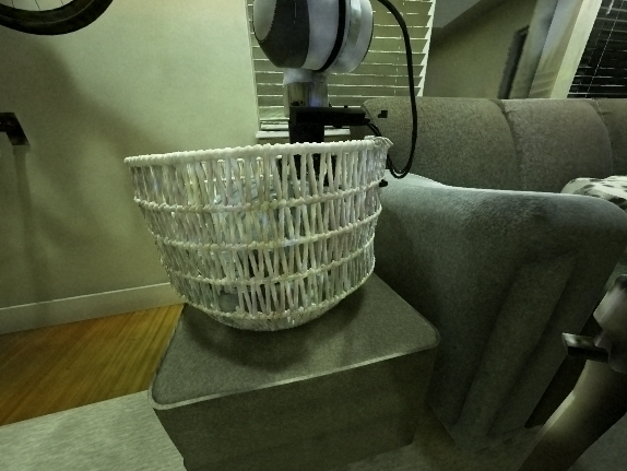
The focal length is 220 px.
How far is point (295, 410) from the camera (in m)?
0.36
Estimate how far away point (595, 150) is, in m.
1.05
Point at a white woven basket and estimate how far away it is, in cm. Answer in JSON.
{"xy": [158, 214], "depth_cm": 32.4}
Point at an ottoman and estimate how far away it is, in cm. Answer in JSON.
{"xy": [335, 381], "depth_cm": 35.7}
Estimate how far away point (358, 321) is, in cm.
45.3
